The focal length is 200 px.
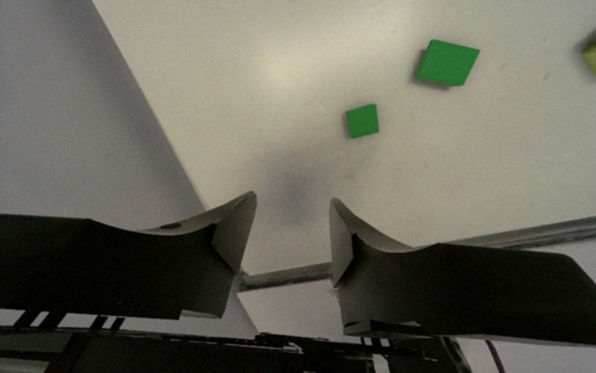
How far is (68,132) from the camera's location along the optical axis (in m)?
0.204

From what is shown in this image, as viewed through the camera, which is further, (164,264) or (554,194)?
(554,194)

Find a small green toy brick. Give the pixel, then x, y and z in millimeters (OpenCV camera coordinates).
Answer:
(365, 123), at (78, -72, 227)

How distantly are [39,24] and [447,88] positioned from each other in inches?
17.41

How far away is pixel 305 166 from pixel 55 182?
257 mm

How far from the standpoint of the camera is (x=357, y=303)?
0.273 feet

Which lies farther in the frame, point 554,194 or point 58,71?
point 554,194

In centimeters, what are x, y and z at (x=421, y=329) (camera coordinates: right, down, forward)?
(4.1, 4.8, 6.6)

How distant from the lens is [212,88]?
247mm

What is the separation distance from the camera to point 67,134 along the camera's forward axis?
7.98 inches

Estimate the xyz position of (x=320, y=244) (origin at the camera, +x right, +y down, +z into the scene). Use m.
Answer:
(0.038, 0.097, 0.330)

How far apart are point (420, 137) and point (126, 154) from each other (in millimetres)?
380

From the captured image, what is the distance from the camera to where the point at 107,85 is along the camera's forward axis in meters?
0.255

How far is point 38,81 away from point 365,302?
33.4 cm

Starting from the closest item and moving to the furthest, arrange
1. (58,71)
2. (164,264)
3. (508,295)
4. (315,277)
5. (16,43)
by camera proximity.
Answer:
(508,295), (164,264), (16,43), (58,71), (315,277)

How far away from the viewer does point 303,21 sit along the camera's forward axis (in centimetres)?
21.3

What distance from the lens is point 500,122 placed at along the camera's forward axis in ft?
0.777

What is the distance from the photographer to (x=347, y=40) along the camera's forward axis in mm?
217
